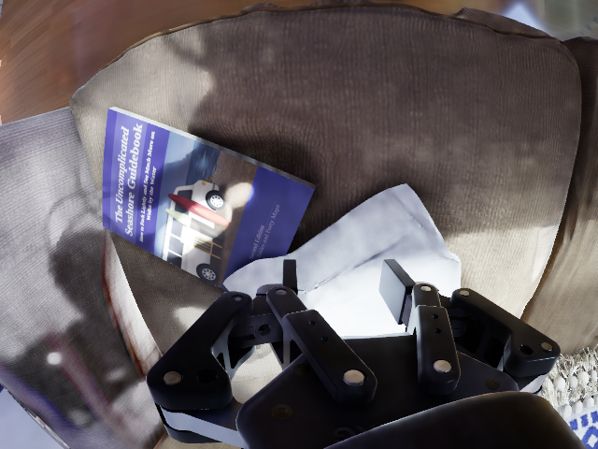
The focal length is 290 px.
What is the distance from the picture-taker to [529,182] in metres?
0.20

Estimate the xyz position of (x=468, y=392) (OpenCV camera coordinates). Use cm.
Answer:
(4.8, 4.7, 6.4)

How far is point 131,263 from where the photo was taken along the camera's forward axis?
349 millimetres

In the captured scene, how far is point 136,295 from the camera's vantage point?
1.237ft

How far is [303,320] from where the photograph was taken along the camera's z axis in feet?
0.30

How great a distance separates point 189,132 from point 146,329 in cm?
38.7

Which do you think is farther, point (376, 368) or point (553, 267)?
point (553, 267)

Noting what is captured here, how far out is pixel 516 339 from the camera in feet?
0.26

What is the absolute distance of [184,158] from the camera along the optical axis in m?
0.25

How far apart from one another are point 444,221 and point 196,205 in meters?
0.23

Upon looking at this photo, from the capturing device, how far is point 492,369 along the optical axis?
7.1cm

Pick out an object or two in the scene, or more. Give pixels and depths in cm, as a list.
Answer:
- blue book [176, 207]: 28.0 cm

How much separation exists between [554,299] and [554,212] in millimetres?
140

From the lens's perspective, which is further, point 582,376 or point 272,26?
point 582,376

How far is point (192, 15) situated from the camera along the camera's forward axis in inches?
23.71

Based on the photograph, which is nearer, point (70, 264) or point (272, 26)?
point (272, 26)

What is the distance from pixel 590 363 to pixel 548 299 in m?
0.16

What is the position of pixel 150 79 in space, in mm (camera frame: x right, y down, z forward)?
(-142, -139, 233)
